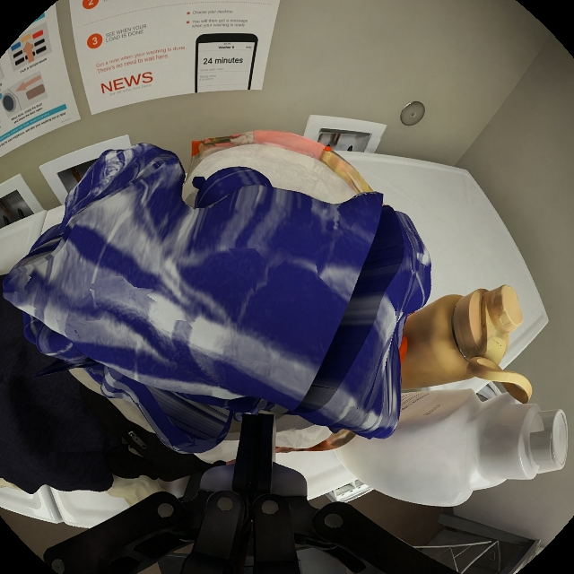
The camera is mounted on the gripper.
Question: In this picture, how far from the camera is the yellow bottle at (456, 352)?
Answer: approx. 18.6 cm

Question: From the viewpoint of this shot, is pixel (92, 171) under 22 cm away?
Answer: yes

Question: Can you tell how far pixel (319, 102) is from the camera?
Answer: approx. 55.4 cm

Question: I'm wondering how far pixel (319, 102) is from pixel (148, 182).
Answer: approx. 66.8 cm

